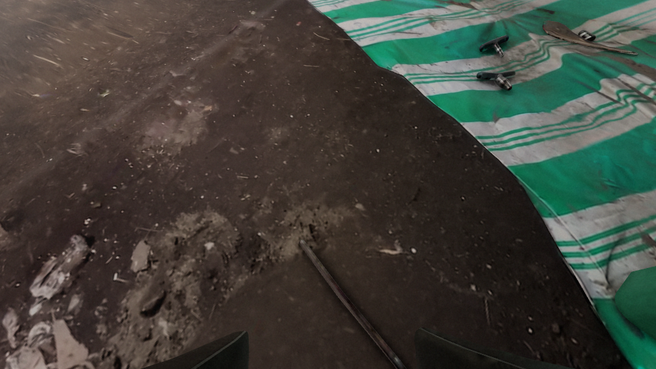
- Quick check: fingertips to the point at (x=325, y=125), along the approach axis, how far (millimetres)?
- 329 millimetres.
- Sideways distance, fingertips to the point at (x=56, y=247) (millimetres)?
- Left: 335 millimetres.
- How much up or down, in gripper terms, separates the jaws' aim from the point at (x=325, y=125) (millimetres)?
- Up: 155 millimetres.
- How far away along the pointing direction is the point at (x=56, y=247) from the gripper fingertips (millimetres)?
- 241 millimetres.
